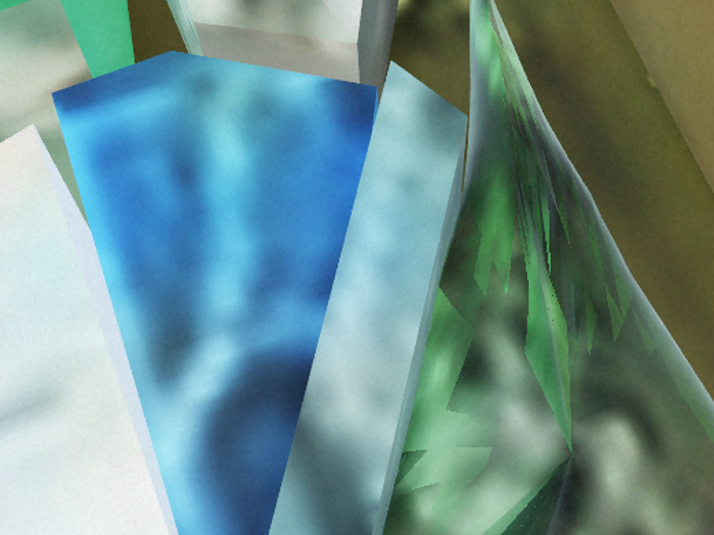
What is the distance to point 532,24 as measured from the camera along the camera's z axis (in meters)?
0.31

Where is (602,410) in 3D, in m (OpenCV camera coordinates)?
(0.036, 0.021, 0.166)

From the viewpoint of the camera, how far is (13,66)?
0.716 feet

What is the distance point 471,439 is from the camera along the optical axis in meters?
0.17

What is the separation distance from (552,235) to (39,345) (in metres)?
0.08

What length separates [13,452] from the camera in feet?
0.57

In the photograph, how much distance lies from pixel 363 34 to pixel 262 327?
0.09 metres

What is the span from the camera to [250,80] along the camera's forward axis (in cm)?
20.3

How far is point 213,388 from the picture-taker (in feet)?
0.59

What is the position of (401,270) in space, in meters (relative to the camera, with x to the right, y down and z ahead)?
(0.007, 0.000, 0.176)

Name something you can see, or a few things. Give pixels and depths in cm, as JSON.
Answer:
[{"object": "blue container", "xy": [335, 471], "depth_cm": 16.4}]

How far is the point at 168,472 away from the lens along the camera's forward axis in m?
0.17

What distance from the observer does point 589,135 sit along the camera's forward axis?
0.965 ft
